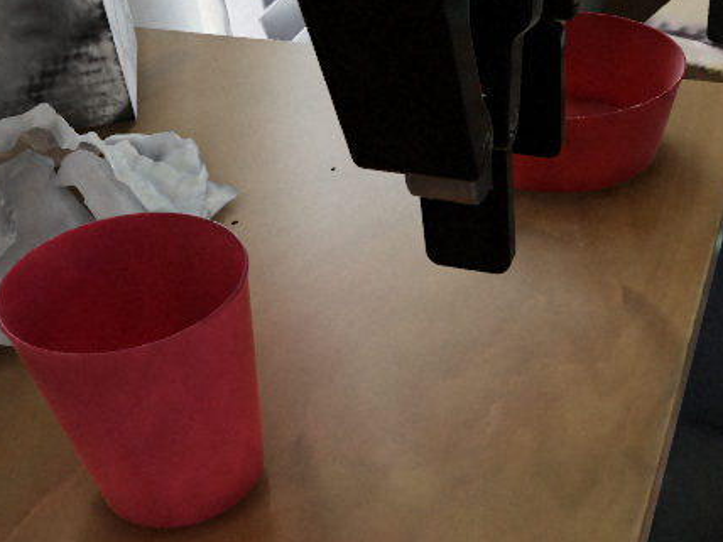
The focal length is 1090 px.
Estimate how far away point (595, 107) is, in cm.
58.6
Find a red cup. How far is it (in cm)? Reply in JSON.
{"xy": [117, 355], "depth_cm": 30.3}
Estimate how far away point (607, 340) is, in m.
0.435
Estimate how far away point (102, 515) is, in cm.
36.9
